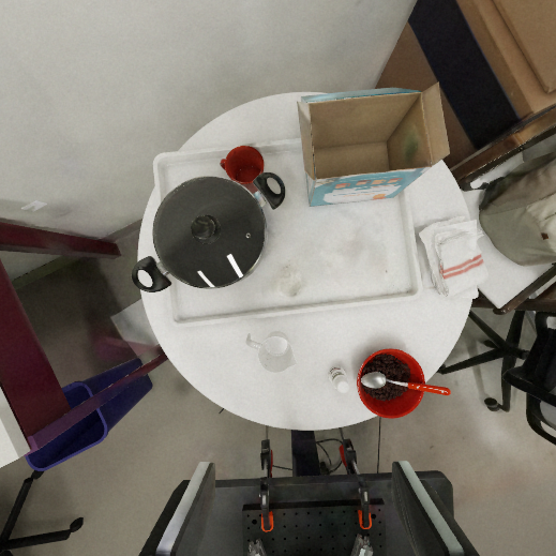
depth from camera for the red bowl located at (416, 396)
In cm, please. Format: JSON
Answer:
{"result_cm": 52.9}
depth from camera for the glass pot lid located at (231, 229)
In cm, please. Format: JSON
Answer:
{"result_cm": 46.3}
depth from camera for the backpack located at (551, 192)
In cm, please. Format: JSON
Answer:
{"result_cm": 57.2}
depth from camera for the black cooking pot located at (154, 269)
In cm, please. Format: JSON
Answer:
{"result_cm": 49.3}
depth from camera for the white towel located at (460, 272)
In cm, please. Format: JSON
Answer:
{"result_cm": 52.5}
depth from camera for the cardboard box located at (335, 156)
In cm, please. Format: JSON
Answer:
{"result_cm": 57.3}
